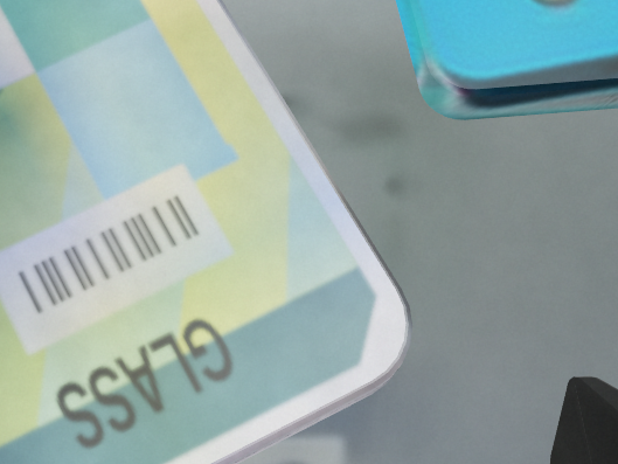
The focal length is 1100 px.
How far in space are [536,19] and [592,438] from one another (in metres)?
0.106

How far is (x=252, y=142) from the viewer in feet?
0.644

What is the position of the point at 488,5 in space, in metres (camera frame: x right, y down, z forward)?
(0.033, -0.042, 0.208)

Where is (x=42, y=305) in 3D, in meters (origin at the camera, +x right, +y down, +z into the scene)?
(-0.046, 0.013, 0.184)

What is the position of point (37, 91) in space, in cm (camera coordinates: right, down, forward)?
(-5.0, -2.6, 19.8)

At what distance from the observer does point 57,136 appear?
195 millimetres

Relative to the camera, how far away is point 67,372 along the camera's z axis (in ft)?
0.593

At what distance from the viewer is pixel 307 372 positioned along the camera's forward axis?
183mm

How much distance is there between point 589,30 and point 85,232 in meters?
0.098

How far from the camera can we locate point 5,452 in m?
0.176

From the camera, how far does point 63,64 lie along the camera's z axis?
20.0cm

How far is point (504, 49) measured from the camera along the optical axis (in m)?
0.205

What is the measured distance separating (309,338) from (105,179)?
0.046m

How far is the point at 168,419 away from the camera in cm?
17.9

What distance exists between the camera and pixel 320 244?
191 millimetres
